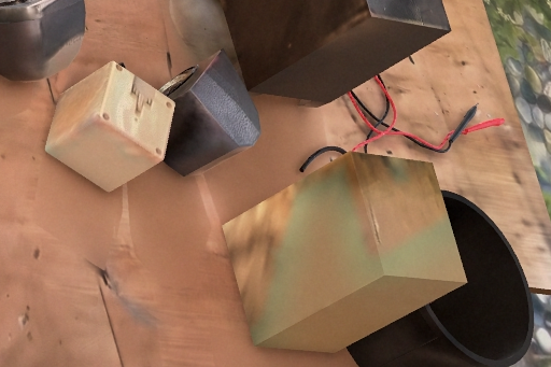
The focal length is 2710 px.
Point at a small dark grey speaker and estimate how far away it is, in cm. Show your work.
Pixel: (201, 92)
Edge pixels: (177, 75), (224, 161)
Apparent span = sqrt((224 - 177)**2 + (161 - 75)**2) = 98 px
Actual span ~ 11.4 cm
Distance from the camera = focal length * actual span / apparent span = 2710 * 11.4 / 98 = 315.2 cm
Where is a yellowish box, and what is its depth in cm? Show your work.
Pixel: (321, 248)
Edge pixels: (243, 304), (443, 198)
Apparent span = sqrt((443 - 243)**2 + (304 - 198)**2) = 226 px
Actual span ~ 25.8 cm
Distance from the camera = focal length * actual span / apparent span = 2710 * 25.8 / 226 = 309.4 cm
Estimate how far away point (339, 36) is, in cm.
314.5
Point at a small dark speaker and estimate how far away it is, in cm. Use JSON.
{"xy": [34, 17], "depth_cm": 289.0}
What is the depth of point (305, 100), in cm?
334.2
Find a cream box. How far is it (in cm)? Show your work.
Pixel: (113, 130)
Edge pixels: (80, 174), (142, 80)
Apparent span = sqrt((142 - 80)**2 + (174 - 80)**2) = 113 px
Actual span ~ 12.4 cm
Distance from the camera = focal length * actual span / apparent span = 2710 * 12.4 / 113 = 297.4 cm
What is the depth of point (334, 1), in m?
3.155
